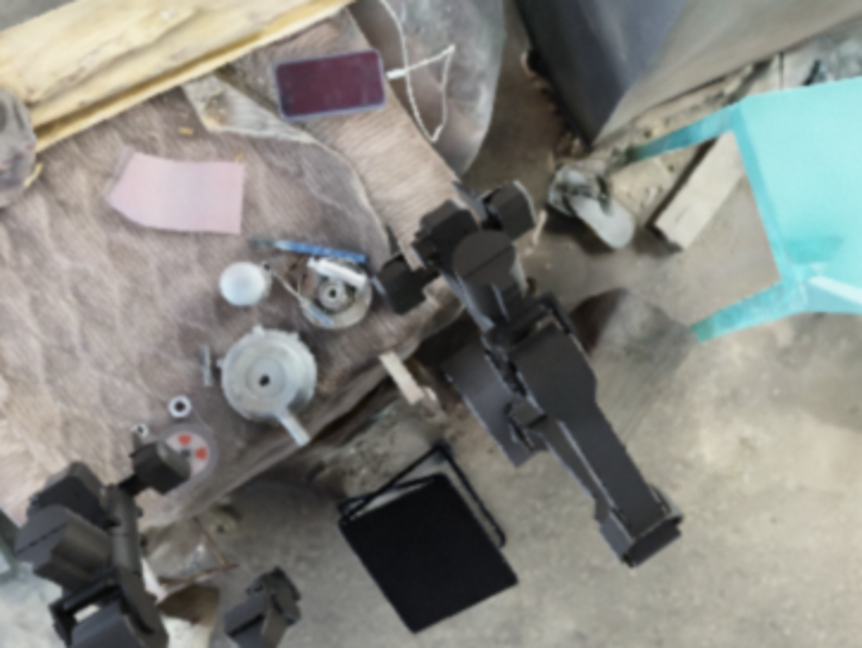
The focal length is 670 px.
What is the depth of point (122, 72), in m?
0.897
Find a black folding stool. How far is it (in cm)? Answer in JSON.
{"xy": [446, 549], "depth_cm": 130.6}
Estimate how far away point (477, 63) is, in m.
1.120
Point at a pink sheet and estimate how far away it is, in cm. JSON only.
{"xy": [191, 184], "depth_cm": 99.5}
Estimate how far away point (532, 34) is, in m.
1.466
